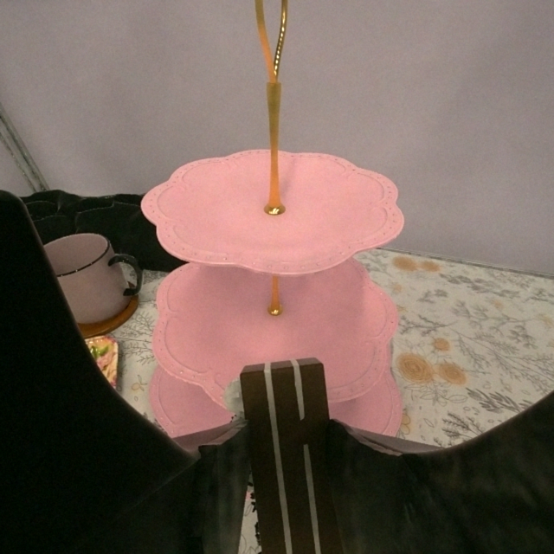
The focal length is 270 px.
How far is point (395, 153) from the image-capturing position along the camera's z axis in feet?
1.40

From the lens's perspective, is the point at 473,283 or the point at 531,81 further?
the point at 473,283

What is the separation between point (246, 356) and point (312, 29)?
0.42 meters

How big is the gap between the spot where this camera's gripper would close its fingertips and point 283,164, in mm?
184

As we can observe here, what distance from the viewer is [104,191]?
670mm

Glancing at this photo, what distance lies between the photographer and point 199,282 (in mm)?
257

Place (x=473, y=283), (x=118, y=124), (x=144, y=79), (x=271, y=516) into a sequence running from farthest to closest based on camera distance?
(x=118, y=124)
(x=144, y=79)
(x=473, y=283)
(x=271, y=516)

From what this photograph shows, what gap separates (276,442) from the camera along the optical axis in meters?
0.10

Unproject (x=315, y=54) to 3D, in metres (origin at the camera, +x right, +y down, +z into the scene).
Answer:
(0.053, -0.307, 0.379)

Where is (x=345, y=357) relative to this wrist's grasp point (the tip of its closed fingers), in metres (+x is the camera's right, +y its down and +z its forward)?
(0.047, 0.005, 0.095)

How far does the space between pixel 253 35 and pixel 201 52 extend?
88mm

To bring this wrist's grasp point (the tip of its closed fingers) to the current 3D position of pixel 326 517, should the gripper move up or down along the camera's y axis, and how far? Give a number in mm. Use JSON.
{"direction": "down", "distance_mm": 33}

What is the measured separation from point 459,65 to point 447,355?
36.0cm

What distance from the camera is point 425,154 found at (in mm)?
414

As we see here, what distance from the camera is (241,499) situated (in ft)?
0.26

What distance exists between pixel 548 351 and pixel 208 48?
2.041ft

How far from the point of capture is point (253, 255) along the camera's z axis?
13.0cm

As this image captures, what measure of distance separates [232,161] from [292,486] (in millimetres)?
208

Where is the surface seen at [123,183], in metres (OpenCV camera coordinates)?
(-0.356, -0.216, 0.635)

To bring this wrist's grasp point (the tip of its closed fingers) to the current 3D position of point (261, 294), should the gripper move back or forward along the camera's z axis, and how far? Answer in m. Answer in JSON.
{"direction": "forward", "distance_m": 0.159}

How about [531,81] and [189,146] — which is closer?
[531,81]

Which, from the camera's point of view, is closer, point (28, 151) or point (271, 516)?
point (271, 516)

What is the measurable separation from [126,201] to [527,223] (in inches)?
27.07

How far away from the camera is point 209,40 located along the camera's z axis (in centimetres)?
40.6

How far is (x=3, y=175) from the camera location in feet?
2.13

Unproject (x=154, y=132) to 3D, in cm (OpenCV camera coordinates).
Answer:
(-23.6, -27.9, 52.8)

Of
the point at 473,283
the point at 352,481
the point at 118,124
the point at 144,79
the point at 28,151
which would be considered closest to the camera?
the point at 352,481
